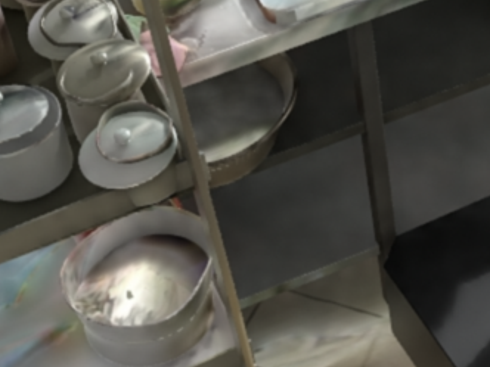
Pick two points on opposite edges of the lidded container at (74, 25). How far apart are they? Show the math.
Real size: about 11.1 cm
Edges: (35, 50), (112, 2)
Size in pixels = sqrt((112 - 35)^2 + (50 - 2)^2) = 91 px
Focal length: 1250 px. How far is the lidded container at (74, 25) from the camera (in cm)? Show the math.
Depth = focal length * real size / size in pixels = 1250 * 11.1 / 91 = 152.5 cm
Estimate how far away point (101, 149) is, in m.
1.365
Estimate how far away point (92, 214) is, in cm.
138.1
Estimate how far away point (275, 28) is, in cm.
208.0
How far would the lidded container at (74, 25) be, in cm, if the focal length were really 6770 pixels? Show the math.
Depth = focal length * real size / size in pixels = 6770 * 11.1 / 91 = 825.8 cm
